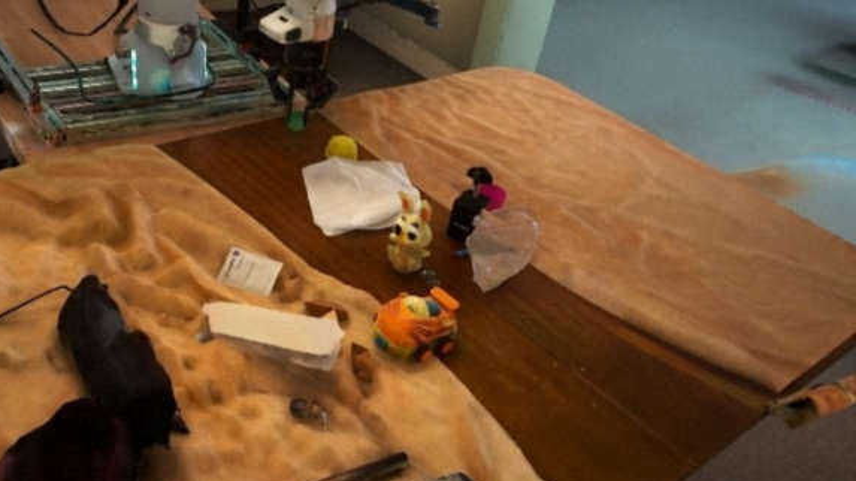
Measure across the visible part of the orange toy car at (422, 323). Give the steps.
True size: about 12.0 cm
Edges: (373, 321), (457, 326)
Size in the image = sqrt((457 - 373)^2 + (326 - 321)^2) = 84 px
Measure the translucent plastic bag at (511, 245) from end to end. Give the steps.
True size: about 10.8 cm
Edges: (470, 255), (536, 240)
Size in the image = sqrt((536 - 470)^2 + (255 - 240)^2) = 68 px
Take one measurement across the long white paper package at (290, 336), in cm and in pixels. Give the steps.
True size: about 17.9 cm
Edges: (206, 316), (340, 348)
Size in the image = sqrt((340 - 206)^2 + (348 - 316)^2) = 138 px
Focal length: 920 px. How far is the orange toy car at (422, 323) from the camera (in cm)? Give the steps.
Depth = focal length * true size / size in the image = 920 * 12.0 / 84 = 131.4 cm
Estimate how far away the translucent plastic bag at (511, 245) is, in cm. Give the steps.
Depth = focal length * true size / size in the image = 920 * 10.8 / 68 = 146.1 cm
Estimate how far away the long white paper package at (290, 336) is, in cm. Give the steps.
Depth = focal length * true size / size in the image = 920 * 17.9 / 138 = 119.3 cm
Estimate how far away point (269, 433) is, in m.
1.09
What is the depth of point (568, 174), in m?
1.78
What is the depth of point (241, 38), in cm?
200.3
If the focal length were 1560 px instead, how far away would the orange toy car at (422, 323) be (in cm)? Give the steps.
Depth = focal length * true size / size in the image = 1560 * 12.0 / 84 = 222.9 cm
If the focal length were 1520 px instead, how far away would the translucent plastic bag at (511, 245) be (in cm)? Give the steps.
Depth = focal length * true size / size in the image = 1520 * 10.8 / 68 = 241.4 cm
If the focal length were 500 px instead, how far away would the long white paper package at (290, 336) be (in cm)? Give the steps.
Depth = focal length * true size / size in the image = 500 * 17.9 / 138 = 64.9 cm
